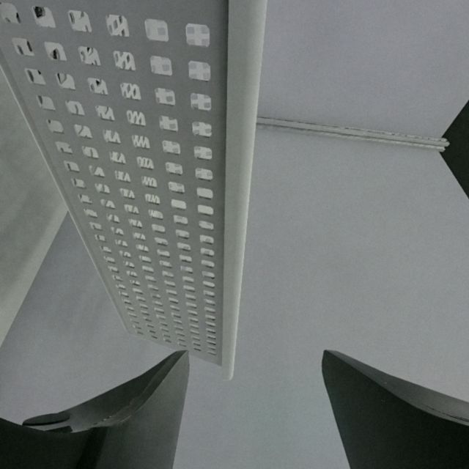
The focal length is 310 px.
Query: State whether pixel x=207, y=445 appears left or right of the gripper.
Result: left
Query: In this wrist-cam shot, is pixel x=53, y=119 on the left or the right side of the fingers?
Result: left
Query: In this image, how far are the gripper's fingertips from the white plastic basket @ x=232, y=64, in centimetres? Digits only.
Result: 10.1
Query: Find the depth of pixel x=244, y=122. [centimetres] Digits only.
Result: 10.4
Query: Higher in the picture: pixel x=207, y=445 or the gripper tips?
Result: the gripper tips
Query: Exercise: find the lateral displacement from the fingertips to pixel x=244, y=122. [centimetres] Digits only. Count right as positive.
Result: -0.5
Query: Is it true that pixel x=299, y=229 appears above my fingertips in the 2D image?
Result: yes
